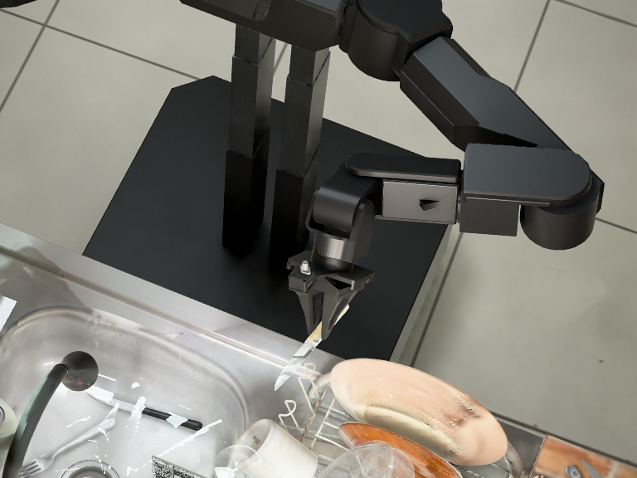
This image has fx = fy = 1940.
the black spray tap @ (82, 370) depth estimate:
2.55 m
the wire dish rack @ (317, 396) depth:
2.80 m
the cream handled knife @ (295, 362) observed depth:
2.54 m
lens-to-steel sink basin @ (209, 366) distance:
2.90 m
distance camera to the point at (399, 377):
2.63 m
the point at (546, 194) observed depth:
2.49 m
the point at (504, 149) range from camera:
2.53 m
the point at (17, 232) distance from viewpoint:
2.97 m
